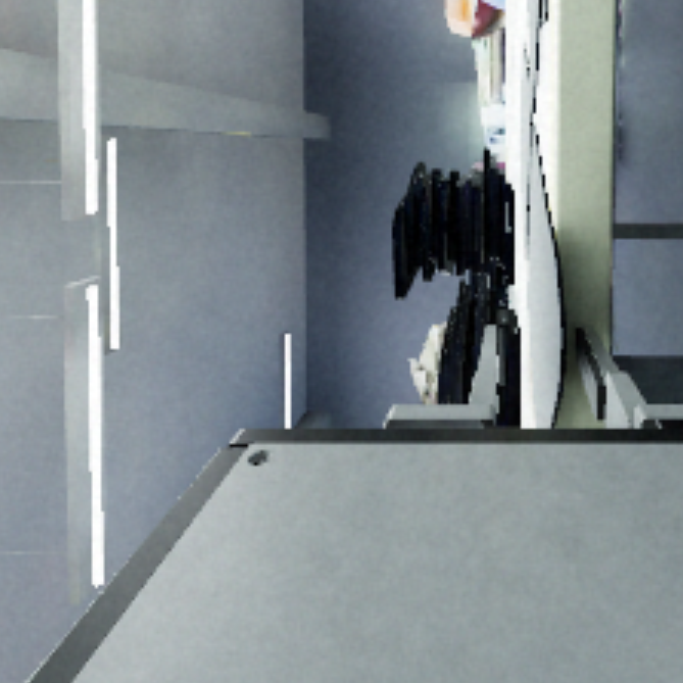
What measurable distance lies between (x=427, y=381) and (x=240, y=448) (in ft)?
4.076

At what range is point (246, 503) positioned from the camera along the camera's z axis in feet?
0.382

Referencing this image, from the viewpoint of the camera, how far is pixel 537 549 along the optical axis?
9.2 cm

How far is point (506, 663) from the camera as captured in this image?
0.260 ft

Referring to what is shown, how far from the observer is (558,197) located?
0.189 metres

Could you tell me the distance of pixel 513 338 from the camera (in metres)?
0.489

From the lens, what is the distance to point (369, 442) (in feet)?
0.413

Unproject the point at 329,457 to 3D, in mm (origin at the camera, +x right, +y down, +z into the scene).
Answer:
(2, 20, 124)

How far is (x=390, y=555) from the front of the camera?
99 mm

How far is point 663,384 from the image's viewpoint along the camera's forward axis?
1.300 ft

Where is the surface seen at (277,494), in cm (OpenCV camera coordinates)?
(-0.7, 2.4, 11.7)

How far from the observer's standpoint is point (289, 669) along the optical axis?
0.087m

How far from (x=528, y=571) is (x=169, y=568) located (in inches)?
2.20

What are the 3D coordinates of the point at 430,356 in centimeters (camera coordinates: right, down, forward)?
(25.5, 1.7, 137.8)

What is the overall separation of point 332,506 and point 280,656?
25mm
